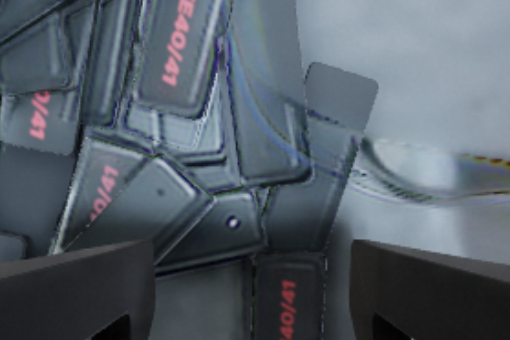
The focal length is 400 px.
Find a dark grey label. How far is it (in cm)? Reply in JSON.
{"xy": [35, 59], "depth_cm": 11.2}
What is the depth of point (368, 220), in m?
0.132
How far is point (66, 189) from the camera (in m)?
0.126
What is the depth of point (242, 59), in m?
0.119
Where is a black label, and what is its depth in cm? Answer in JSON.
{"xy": [278, 339], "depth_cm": 12.9}
